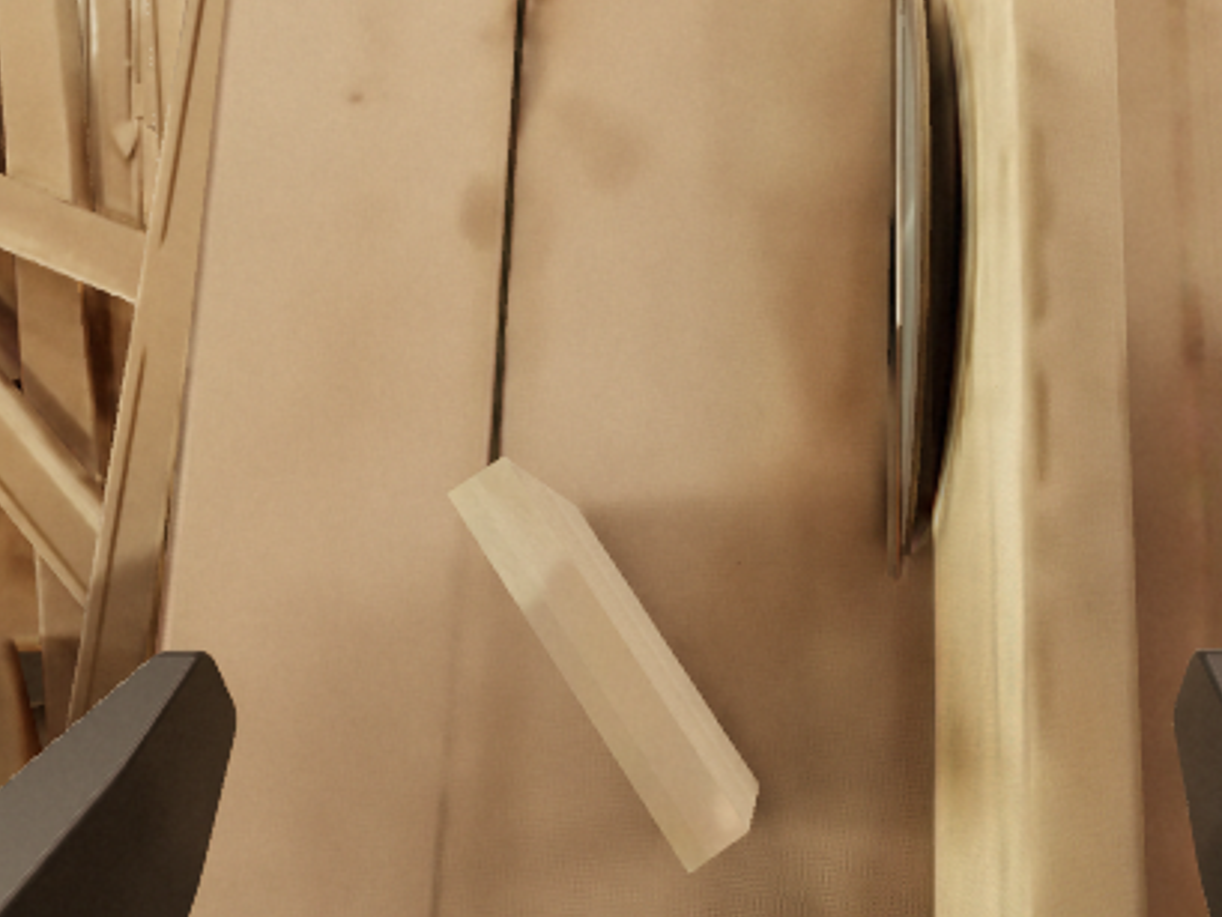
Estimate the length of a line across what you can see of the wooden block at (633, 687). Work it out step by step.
True size ~ 10.4 cm
Endpoints: (491, 463), (732, 842)
Size in pixels = sqrt((732 - 491)**2 + (842 - 463)**2) = 449 px
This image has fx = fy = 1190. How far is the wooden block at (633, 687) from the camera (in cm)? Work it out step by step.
Distance = focal length * true size / size in pixels = 1190 * 10.4 / 449 = 27.6 cm
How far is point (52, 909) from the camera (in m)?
0.085
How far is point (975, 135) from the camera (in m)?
0.355
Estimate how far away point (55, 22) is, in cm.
123.5
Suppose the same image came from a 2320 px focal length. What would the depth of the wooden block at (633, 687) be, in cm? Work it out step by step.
Distance = focal length * true size / size in pixels = 2320 * 10.4 / 449 = 53.7 cm
